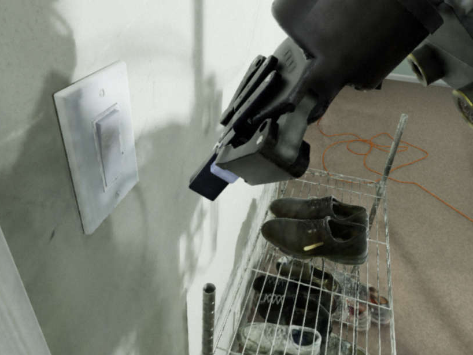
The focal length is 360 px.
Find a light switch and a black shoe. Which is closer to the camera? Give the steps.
Light switch: pixel (98, 89), depth ≈ 26.3 cm
Black shoe: pixel (319, 244), depth ≈ 103.7 cm
Comparison: 26.3 < 103.7
Answer: light switch
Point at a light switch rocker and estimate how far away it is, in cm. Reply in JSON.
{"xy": [107, 150], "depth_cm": 28.8}
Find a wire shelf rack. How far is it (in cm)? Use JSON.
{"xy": [208, 301], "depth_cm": 59.8}
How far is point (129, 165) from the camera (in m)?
0.33
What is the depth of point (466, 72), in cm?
19.2
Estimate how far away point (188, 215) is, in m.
0.55
